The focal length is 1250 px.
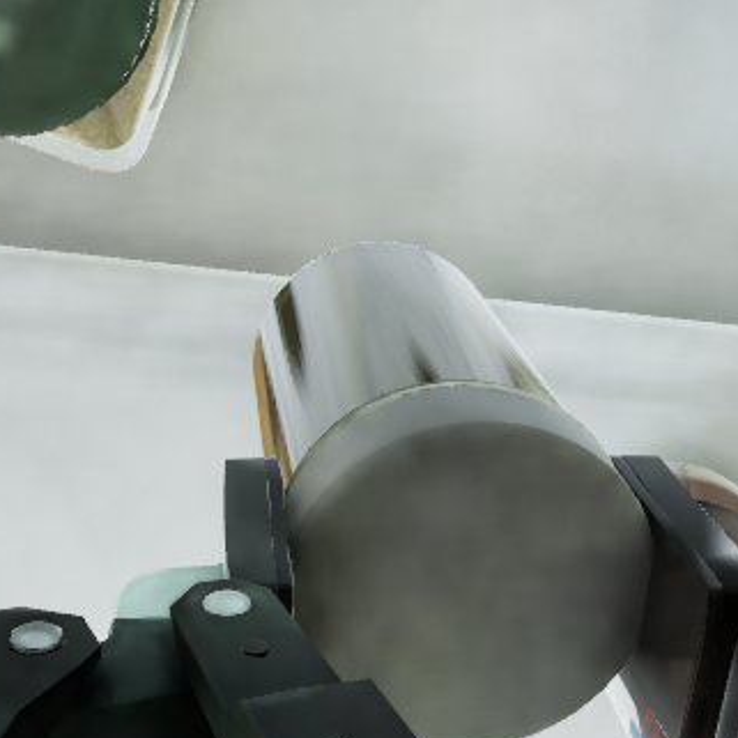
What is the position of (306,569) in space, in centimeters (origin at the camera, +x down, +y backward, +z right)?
(2.3, -14.4, -0.7)

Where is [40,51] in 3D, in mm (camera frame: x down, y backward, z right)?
(-43, -173, -45)

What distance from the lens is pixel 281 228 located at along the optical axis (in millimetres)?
301

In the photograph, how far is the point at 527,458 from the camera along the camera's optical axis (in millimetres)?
143

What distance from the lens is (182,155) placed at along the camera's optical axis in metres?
0.293

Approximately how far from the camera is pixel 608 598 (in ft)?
0.494

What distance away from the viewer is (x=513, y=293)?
31.2cm

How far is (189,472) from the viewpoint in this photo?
27.3 centimetres

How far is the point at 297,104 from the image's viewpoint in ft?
0.960

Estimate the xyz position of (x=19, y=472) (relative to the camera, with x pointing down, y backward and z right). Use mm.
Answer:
(23, -269, -77)

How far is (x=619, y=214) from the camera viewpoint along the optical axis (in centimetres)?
30.9

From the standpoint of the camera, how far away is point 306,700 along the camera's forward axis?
3.93 inches
